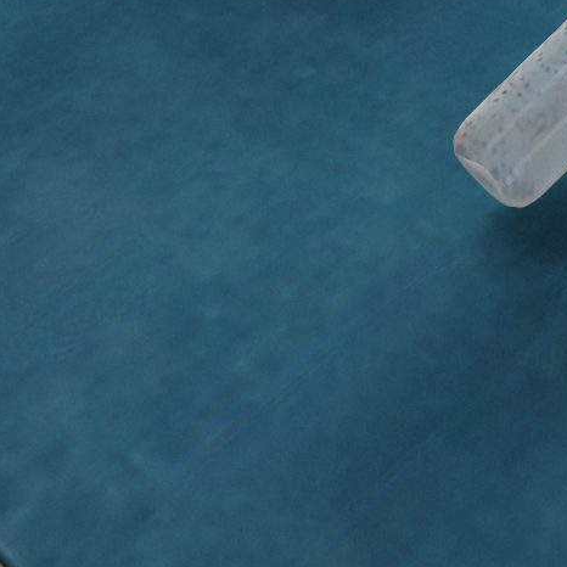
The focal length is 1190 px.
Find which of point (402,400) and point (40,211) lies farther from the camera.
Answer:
point (40,211)
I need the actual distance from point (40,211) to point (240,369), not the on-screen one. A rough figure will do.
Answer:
0.21 meters
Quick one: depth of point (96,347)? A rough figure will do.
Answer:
0.72 meters
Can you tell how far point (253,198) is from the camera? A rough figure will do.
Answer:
0.77 meters
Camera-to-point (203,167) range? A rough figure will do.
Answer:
0.80 meters
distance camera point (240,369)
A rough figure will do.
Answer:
0.69 meters
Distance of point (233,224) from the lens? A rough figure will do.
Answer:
0.76 meters
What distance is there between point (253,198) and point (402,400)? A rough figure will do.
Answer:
0.19 meters
